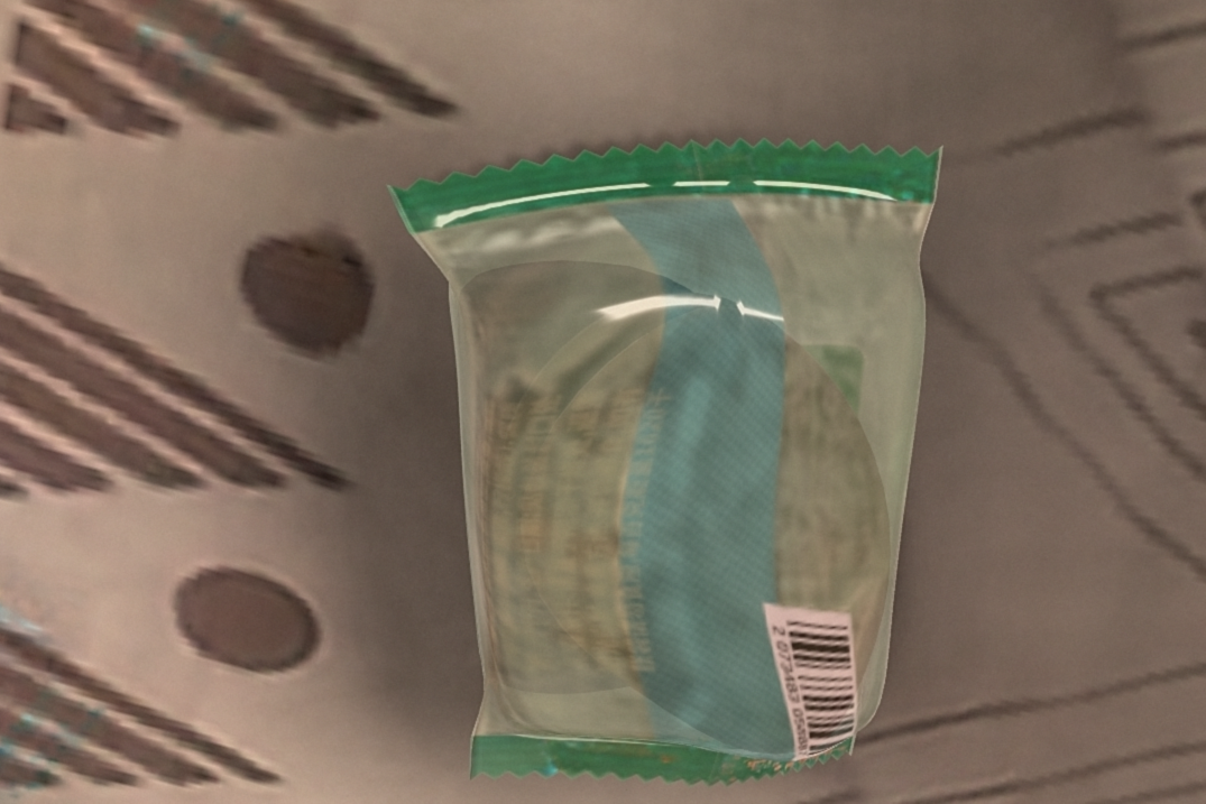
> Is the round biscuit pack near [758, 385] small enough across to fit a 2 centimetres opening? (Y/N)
N
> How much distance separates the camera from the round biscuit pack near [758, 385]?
Estimated at 145 millimetres.
